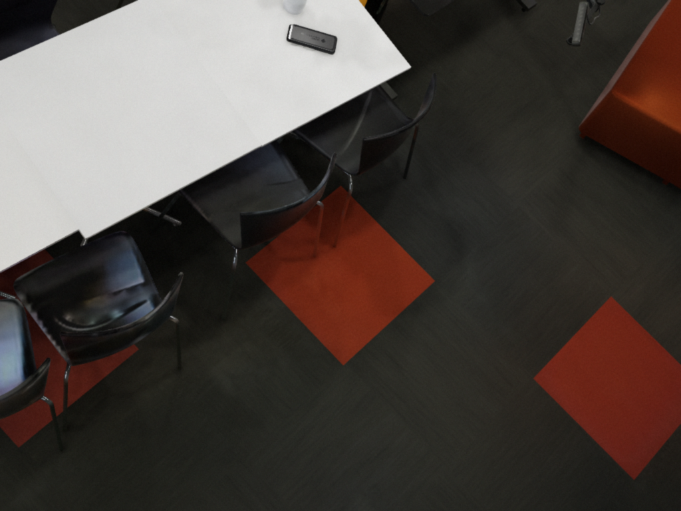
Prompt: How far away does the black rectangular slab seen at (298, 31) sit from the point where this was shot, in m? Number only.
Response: 4.46

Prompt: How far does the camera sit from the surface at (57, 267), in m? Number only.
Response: 4.10

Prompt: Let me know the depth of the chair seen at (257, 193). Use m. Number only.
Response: 4.44

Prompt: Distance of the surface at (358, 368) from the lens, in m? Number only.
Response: 4.74

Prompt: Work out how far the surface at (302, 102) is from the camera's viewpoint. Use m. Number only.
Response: 4.36

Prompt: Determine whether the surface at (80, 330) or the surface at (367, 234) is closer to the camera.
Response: surface at (80, 330)

